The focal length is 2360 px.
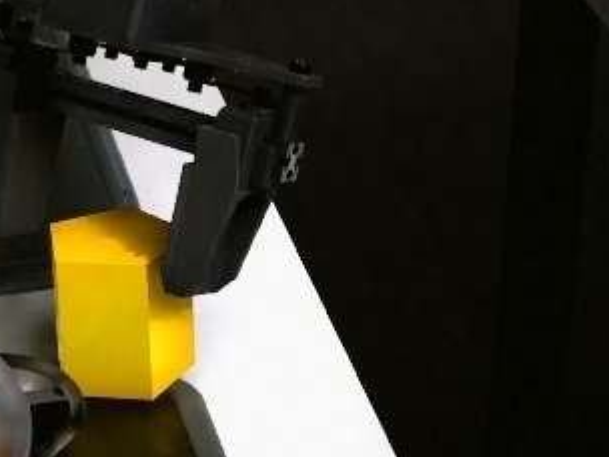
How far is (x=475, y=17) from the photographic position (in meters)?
2.08

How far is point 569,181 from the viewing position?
4.585 feet

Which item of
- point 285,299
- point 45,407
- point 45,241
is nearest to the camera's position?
point 45,407

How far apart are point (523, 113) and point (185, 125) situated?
0.79m

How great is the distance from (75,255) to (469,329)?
1060 mm

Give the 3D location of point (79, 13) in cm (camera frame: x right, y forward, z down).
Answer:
(-5.6, 59.1, -5.4)

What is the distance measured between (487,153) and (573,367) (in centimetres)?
29.6

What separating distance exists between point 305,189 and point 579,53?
50.2cm

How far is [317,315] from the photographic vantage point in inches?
26.64

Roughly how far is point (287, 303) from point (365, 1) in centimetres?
144.2

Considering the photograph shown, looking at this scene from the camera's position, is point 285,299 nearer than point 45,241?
Yes

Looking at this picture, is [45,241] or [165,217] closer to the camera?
[165,217]

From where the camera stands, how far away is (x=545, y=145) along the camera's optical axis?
138.0cm

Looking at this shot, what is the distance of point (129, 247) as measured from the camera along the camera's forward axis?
2.050ft

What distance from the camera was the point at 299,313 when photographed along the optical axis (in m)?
0.68

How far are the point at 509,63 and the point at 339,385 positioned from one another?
1.38m

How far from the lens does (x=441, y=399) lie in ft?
5.22

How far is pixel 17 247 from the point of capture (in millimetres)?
813

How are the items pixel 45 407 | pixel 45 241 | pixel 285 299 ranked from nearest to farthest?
pixel 45 407 < pixel 285 299 < pixel 45 241

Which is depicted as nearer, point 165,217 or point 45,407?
point 45,407

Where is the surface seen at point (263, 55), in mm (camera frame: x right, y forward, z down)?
(-35, 2014, -147)

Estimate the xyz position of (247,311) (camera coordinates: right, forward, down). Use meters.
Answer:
(-0.016, 0.678, 0.024)

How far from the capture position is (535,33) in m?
1.34
